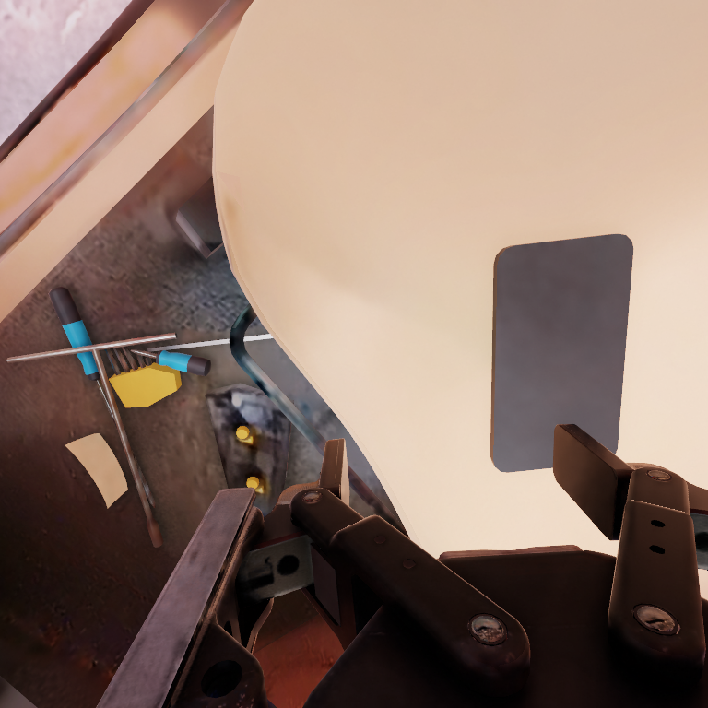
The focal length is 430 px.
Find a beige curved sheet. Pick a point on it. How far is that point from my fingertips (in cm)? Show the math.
Where the fingertips would meet: pixel (444, 445), depth: about 16.6 cm
Beige curved sheet: pixel (105, 464), depth: about 53.6 cm
Forward = object depth - fingertip depth = 53.6 - 16.6 = 37.0 cm
Right of the fingertips: about -34.7 cm
Down from the fingertips: about 10.3 cm
Total distance = sqrt(forward^2 + right^2 + down^2) = sqrt(37.0^2 + (-34.7)^2 + 10.3^2) = 51.8 cm
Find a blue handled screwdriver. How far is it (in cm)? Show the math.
Pixel: (70, 312)
Edges: (55, 287), (83, 346)
Size in the image = sqrt((83 - 55)^2 + (346 - 287)^2) = 65 px
Physical size: about 6.8 cm
Depth = focal length * physical size / size in the image = 430 * 6.8 / 65 = 45.0 cm
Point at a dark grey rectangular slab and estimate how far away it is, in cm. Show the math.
Pixel: (582, 302)
Edges: (492, 352), (624, 354)
Size in the image = sqrt((624 - 492)^2 + (354 - 352)^2) = 132 px
Physical size: about 6.7 cm
Depth = focal length * physical size / size in the image = 430 * 6.7 / 132 = 21.8 cm
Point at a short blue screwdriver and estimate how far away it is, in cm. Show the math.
Pixel: (185, 362)
Edges: (135, 353), (211, 368)
Size in the image = sqrt((211 - 135)^2 + (368 - 353)^2) = 77 px
Physical size: about 8.8 cm
Depth = focal length * physical size / size in the image = 430 * 8.8 / 77 = 49.1 cm
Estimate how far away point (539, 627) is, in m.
0.072
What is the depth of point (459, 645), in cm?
6.3
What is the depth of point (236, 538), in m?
0.094
